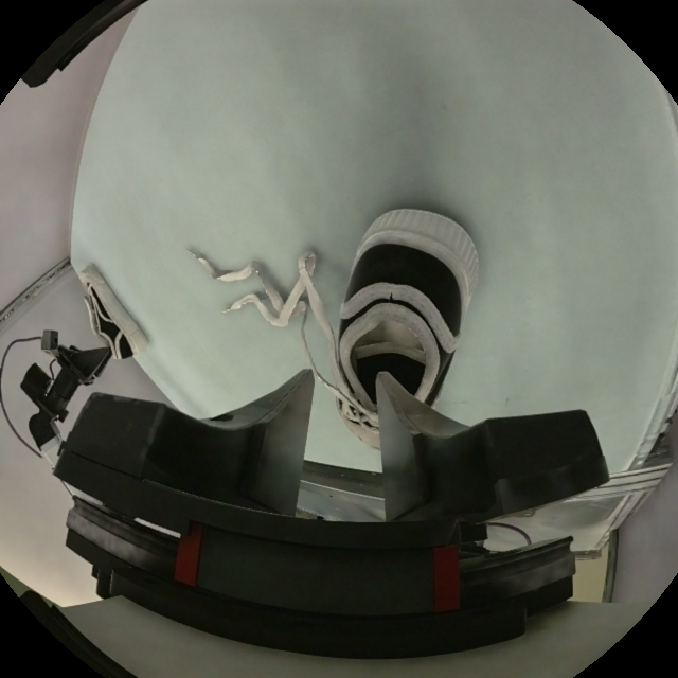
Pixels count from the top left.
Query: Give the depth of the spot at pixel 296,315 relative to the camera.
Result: About 262 millimeters.
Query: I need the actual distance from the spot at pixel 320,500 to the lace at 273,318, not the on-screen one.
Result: About 707 millimeters.
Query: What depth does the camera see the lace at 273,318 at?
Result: About 257 millimeters.
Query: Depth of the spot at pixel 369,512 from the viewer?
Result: About 639 millimeters.
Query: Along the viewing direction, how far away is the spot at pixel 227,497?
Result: About 53 millimeters.
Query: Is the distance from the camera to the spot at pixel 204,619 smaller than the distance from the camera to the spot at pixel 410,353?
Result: Yep.
